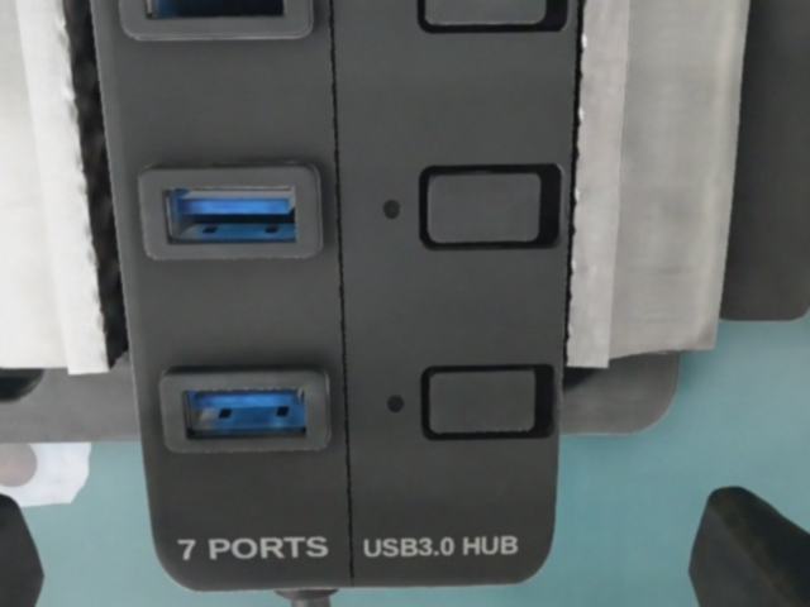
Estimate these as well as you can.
Moving straight along its axis, the tool tip reaches the level of the surface at (670, 115) after 16 mm.
Moving straight along its axis, the tool tip reaches the level of the surface at (125, 209) after 13 mm.
Moving straight along its axis, the tool tip reaches the level of the surface at (366, 171) after 14 mm.
In the tool frame, the up-or-down offset from the tool line to the surface at (366, 171) is 36 mm up.
Relative to the jaws, the side-to-side position of the surface at (670, 115) is 30 mm right.
Lining my fingers up with the surface at (125, 209) takes a sideways move of 24 mm left.
The TCP, moving up or down in the tool frame to center on the surface at (670, 115), needs to go 41 mm up.
